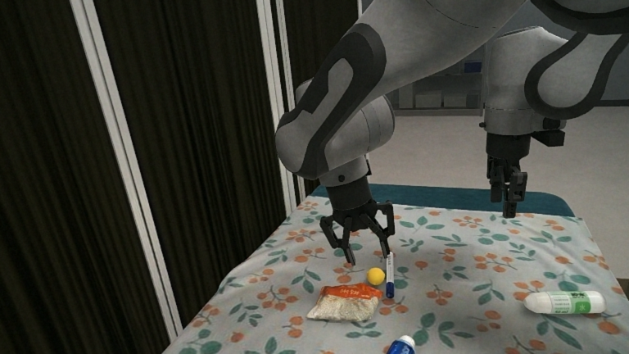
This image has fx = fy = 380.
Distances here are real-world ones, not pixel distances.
The spot at pixel (251, 20) to the spot at pixel (242, 171), how far? Round it. Answer in a sentence.
=> I get 0.47 meters.
The spot at pixel (463, 10) to the spot at pixel (547, 307), how far? Round it. Answer in a sentence.
=> I get 0.54 meters.
The spot at pixel (503, 99) to the spot at pixel (503, 262), how far? Round it. Answer in a sentence.
=> I get 0.34 meters.
Please report the distance between the lens and the spot at pixel (463, 10). Round it. Tell me briefly.
=> 0.30 meters or so.
What's the range from the camera to the spot at pixel (547, 307)? Round it. Tell me briefly.
=> 0.62 meters.
Find the depth of the spot at pixel (328, 35). Round it. Tell me briefly.
=> Maybe 1.83 meters.
Need depth of the spot at pixel (251, 20) from the camera. Round it. Tell me briefly.
=> Somewhere near 1.16 meters.
Check: the spot at pixel (503, 99) nearer than 1 meter to camera? (Y/N)
=> Y
